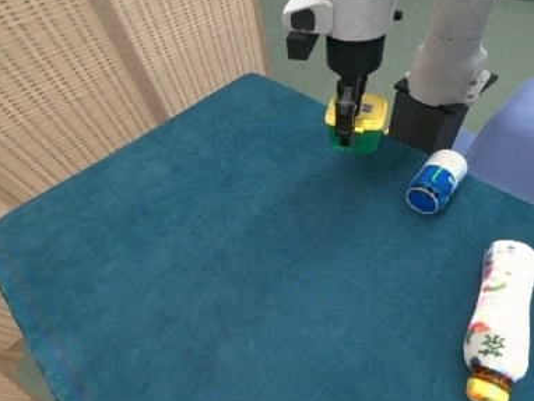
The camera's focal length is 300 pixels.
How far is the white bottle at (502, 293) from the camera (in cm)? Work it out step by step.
Physical size ~ 19.2 cm
Endpoints: (493, 383), (508, 240)
Size in the image = sqrt((508 - 493)**2 + (383 - 240)**2) = 144 px
Depth = focal length * physical size / size in the image = 300 * 19.2 / 144 = 40.0 cm
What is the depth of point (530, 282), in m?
0.398
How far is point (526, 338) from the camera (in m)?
0.358
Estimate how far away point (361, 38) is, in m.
0.345
